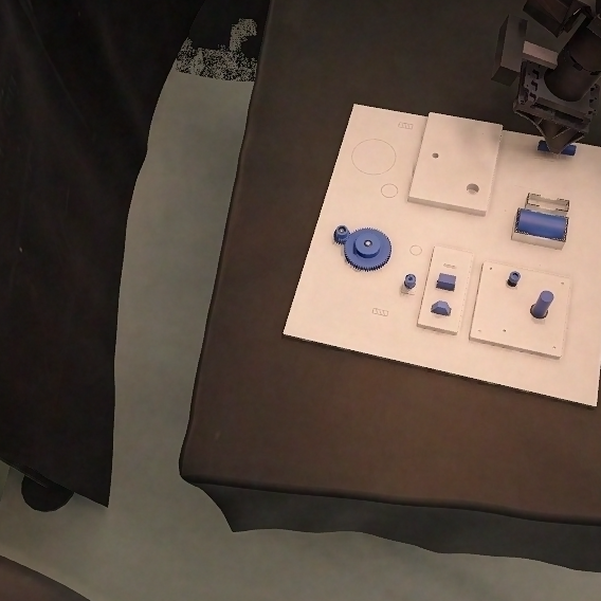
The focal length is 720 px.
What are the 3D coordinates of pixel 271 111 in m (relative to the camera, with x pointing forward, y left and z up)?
(1.072, 0.043, 0.282)

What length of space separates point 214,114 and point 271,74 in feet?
3.20

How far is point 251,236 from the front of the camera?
0.98 meters

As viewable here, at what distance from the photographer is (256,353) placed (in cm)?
90.4

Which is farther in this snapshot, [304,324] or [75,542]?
[75,542]

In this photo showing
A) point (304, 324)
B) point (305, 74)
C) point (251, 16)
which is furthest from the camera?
point (251, 16)

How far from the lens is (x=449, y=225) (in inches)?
37.96

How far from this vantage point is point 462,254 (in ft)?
3.06

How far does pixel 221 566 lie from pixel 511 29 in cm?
116.5

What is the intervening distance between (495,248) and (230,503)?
479 mm

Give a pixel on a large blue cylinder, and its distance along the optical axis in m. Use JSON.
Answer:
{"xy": [532, 226], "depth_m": 0.924}

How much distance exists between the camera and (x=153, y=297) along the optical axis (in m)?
1.79

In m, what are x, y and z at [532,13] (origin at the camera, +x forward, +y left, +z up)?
(0.836, -0.272, 0.336)

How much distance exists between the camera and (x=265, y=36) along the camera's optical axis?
1145mm

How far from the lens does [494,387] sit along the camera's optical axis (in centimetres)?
86.8

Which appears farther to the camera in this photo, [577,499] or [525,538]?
[525,538]

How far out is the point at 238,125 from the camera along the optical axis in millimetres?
2020

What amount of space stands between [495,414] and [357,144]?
428 mm
